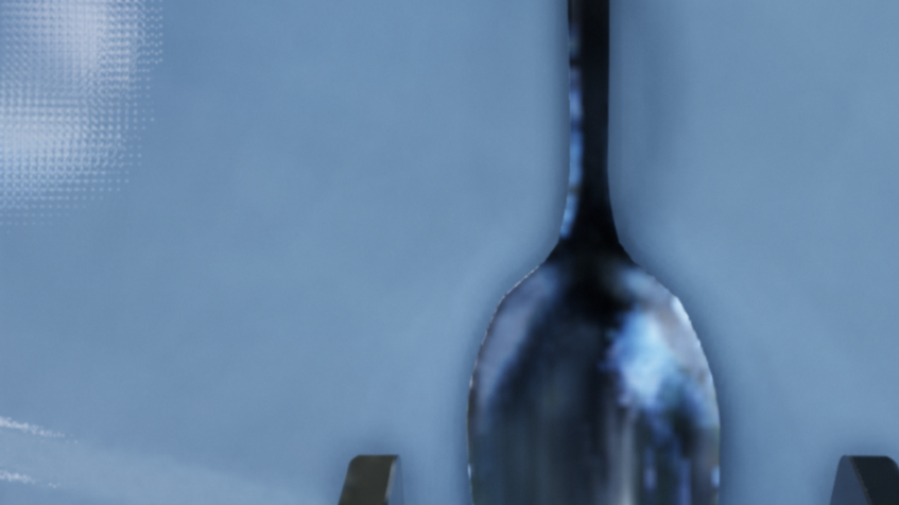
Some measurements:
Q: Is the gripper lined up with the point at column 355, row 16 to within 3 centimeters?
Options: No | Yes
A: No
Q: Is the gripper lined up with the point at column 9, row 145 to within 5 centimeters?
Options: No | Yes
A: No
Q: Is the gripper lined up with the point at column 542, row 412 to within 3 centimeters?
Options: Yes | No
A: Yes
